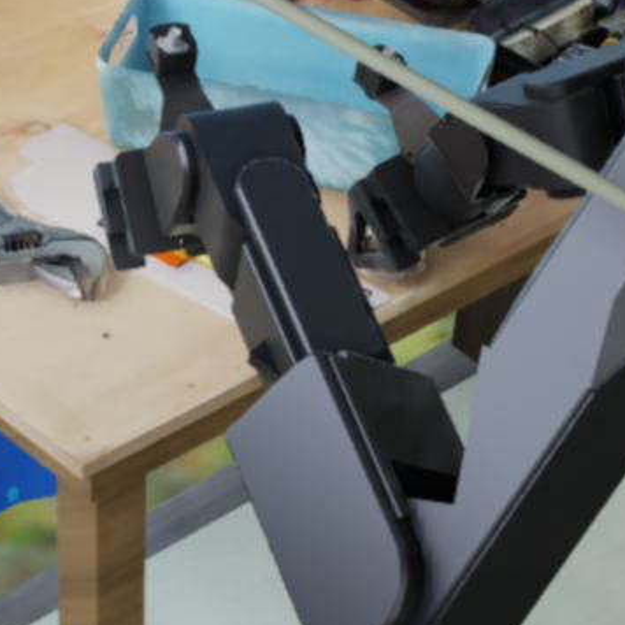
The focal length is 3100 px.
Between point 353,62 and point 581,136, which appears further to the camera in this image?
point 353,62

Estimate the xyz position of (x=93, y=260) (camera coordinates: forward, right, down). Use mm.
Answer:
(2138, -151, -36)

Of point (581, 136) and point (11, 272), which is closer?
point (581, 136)

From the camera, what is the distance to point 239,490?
3153 millimetres

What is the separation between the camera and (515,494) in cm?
156.6

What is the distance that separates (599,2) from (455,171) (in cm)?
42.5

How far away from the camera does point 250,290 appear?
1744 mm

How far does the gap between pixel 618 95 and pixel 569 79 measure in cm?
3.6

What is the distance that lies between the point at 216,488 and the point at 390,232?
3.628 feet

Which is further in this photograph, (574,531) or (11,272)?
(11,272)

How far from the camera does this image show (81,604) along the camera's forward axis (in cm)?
219.1

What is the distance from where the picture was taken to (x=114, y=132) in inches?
89.10

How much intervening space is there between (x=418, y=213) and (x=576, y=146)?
0.154 metres

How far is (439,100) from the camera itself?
5.106 ft

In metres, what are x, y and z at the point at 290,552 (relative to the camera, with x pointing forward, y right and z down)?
(1.637, -0.012, 0.127)

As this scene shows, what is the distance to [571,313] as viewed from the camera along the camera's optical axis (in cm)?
156.5

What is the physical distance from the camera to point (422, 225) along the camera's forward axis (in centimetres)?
206.9
